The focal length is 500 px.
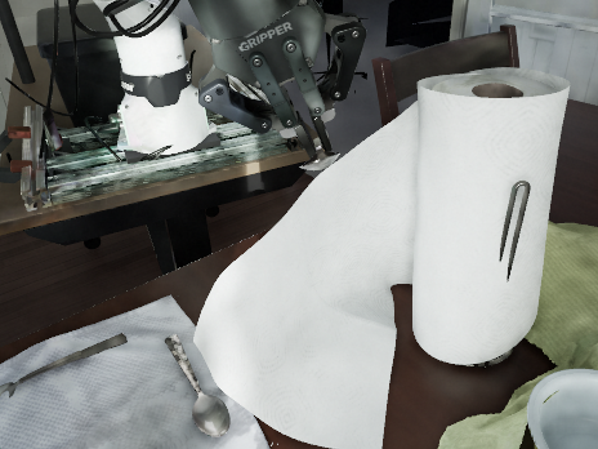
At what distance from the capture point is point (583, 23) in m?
1.098

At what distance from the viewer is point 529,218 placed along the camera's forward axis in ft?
1.464

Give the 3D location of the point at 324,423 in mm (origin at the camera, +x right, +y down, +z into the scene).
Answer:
(25, 193, 503)

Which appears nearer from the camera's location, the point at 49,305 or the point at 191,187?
the point at 191,187

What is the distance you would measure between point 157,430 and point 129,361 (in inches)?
3.94

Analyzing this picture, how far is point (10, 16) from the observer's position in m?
1.289

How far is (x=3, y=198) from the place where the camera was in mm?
882

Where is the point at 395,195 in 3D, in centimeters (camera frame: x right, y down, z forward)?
(10.7, -3.3, 55.5)

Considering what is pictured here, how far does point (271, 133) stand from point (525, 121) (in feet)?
2.080

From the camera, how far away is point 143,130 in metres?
0.887

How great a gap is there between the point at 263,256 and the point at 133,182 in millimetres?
534

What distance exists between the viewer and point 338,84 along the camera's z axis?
363 mm

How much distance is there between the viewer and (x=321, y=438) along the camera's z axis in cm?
49.3

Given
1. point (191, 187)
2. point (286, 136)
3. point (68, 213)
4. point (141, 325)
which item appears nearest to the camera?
point (286, 136)

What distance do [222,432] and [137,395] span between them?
0.377ft

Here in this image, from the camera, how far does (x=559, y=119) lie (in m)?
0.410

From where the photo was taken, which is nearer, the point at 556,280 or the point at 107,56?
the point at 556,280
